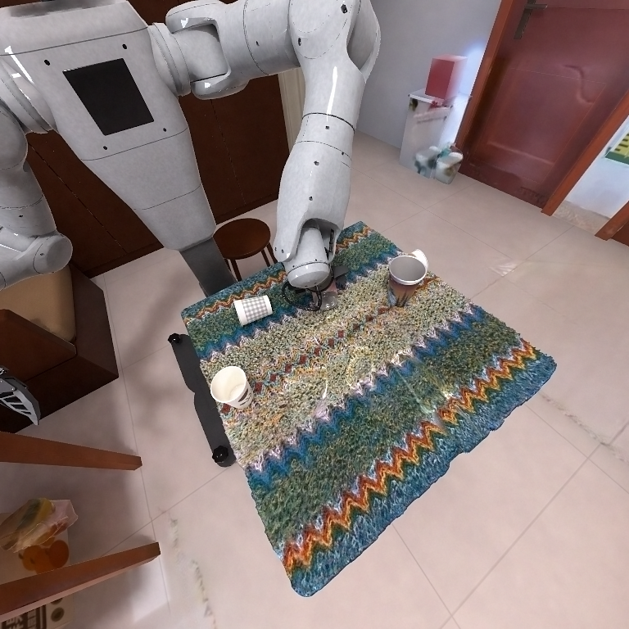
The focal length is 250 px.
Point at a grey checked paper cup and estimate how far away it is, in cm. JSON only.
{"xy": [249, 307], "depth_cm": 64.8}
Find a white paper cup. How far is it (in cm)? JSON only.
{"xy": [226, 389], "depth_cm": 56.0}
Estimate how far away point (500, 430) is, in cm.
110.6
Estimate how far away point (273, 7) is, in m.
0.36
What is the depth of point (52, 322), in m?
1.14
